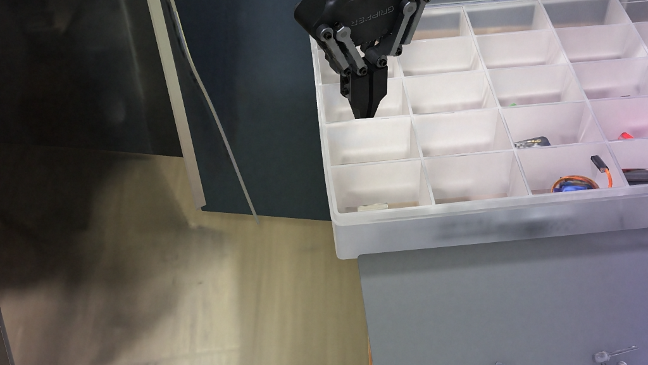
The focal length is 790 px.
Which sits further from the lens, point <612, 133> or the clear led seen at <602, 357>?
Point <612, 133>.

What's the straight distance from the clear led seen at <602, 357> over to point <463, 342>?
0.082 m.

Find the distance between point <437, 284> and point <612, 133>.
0.197 m.

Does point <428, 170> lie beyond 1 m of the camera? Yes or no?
No.

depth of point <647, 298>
0.509 m.

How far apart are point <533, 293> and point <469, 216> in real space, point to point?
0.064 m.

